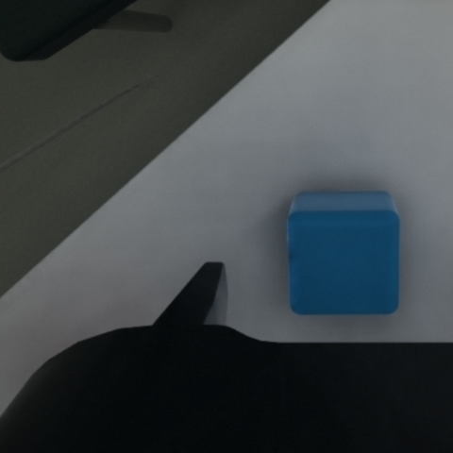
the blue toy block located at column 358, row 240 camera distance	156 millimeters
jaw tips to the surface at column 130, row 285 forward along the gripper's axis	27 millimeters
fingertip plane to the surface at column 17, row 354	19 millimeters
